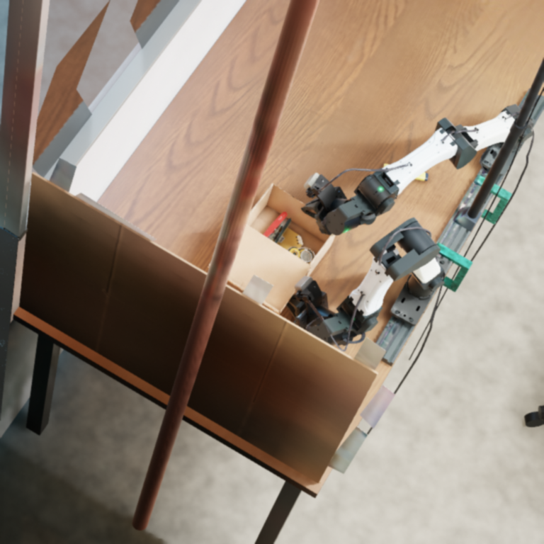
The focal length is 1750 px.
Camera-to-point at x=265, y=42 range? Measure in feet.

14.7

If I'm looking through this camera, how far away is the point at x=173, y=63? Measure in feet.

13.6

Compute the depth of the point at x=45, y=496 in camera coordinates. Measure in feet.

15.1

